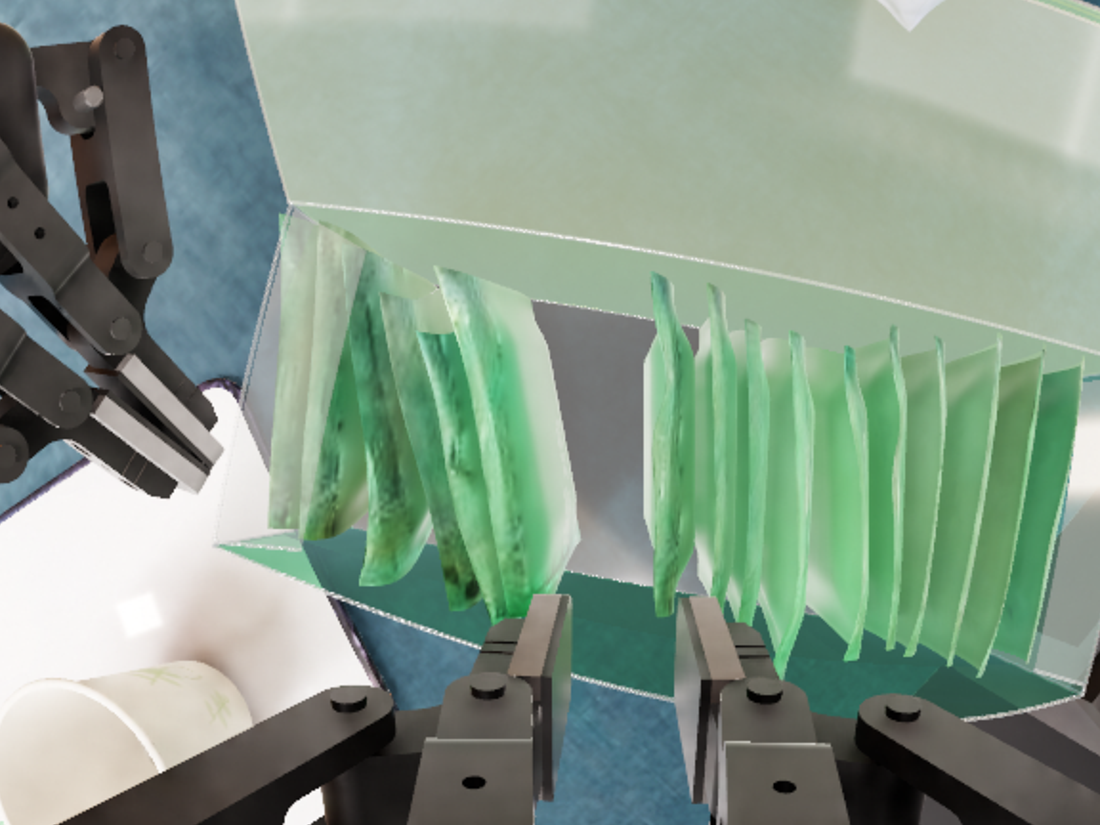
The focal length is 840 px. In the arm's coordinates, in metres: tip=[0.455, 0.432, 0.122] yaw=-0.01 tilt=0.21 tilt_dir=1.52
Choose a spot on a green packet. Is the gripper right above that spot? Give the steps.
Green packet: at (661, 518)
Where the gripper would land: (616, 566)
Offset right in the picture: about 0.010 m
Offset up in the picture: about 0.021 m
Picture right, in the arm's axes = (cos(yaw), sin(yaw)) = (cos(-0.01), sin(-0.01)) = (1.000, -0.010)
Picture up, in the arm's axes = (-sin(yaw), cos(yaw)) = (0.010, 1.000)
Move = offset right * picture right + offset up * picture up = 0.010 * (1.000, -0.010) + 0.021 * (0.010, 1.000) = (0.010, 0.021) m
Target = tip + move = (0.455, 0.432) + (0.010, 0.021) = (0.465, 0.453) m
Length of the move = sqrt(0.010^2 + 0.021^2) = 0.023 m
Lined up (within 0.02 m)? 0.023 >= 0.02, so no
